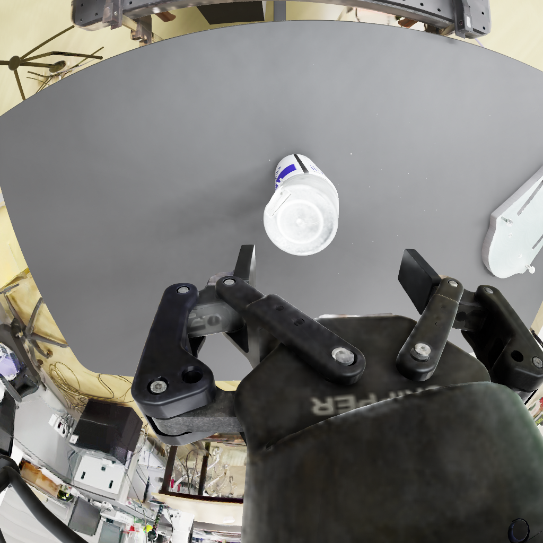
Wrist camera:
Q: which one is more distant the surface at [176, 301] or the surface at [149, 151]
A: surface at [149, 151]
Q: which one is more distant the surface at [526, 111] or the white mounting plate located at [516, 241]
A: white mounting plate located at [516, 241]
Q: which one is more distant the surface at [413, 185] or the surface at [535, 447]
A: surface at [413, 185]
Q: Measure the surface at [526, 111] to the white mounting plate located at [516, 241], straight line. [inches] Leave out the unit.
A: 10.2
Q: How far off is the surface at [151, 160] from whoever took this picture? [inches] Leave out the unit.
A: 15.2
